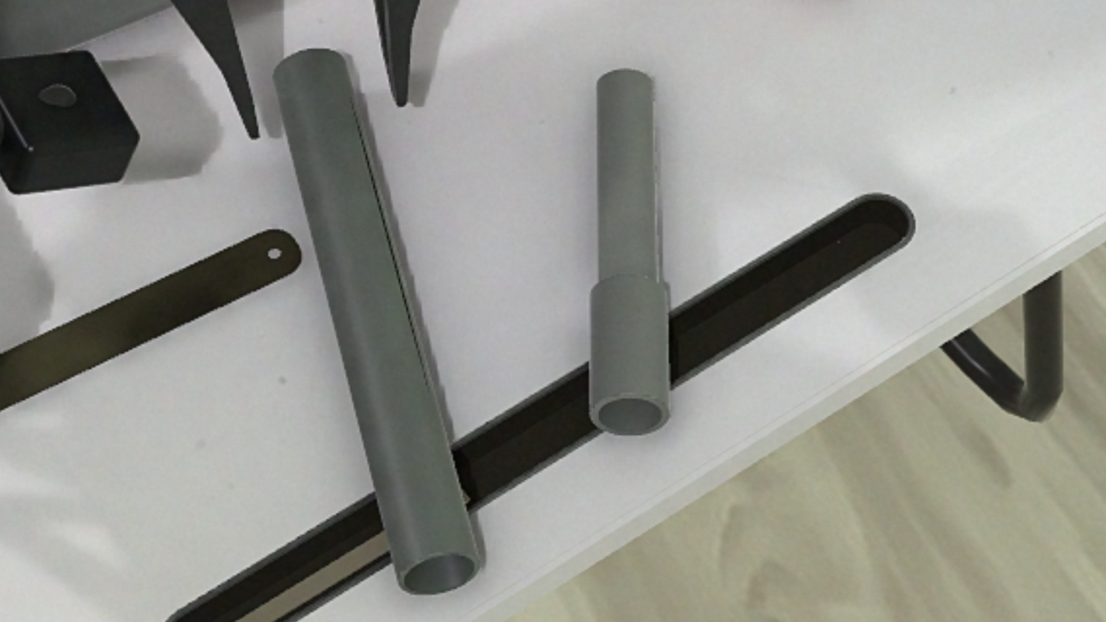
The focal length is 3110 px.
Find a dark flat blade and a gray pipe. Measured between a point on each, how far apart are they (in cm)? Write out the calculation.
Dark flat blade: at (222, 282), depth ≈ 108.9 cm
Gray pipe: at (376, 374), depth ≈ 103.4 cm
Offset across the image ≈ 6.1 cm
Depth offset = 108.9 − 103.4 = 5.5 cm
Distance = √(offset across the image² + depth offset²) = √(6.1² + 5.5²) = 8.2 cm
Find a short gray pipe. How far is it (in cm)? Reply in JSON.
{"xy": [617, 356], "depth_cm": 103.4}
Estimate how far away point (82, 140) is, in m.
0.961
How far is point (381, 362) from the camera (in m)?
1.036
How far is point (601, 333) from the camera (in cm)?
104.4
